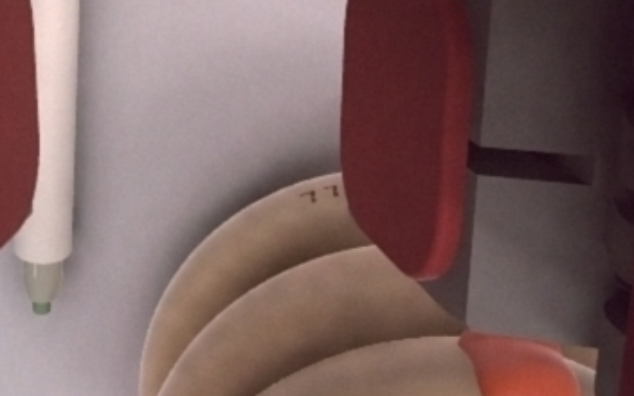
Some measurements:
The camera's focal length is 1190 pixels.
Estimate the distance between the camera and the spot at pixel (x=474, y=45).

10.9 centimetres

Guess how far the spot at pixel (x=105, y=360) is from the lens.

27.9 centimetres

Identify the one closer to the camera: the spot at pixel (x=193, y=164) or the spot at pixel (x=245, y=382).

the spot at pixel (x=245, y=382)

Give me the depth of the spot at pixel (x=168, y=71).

24.7 centimetres

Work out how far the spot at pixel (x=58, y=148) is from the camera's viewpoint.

24.0 centimetres

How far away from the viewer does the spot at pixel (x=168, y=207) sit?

26.2 centimetres

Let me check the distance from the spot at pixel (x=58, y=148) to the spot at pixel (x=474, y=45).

14.7 centimetres

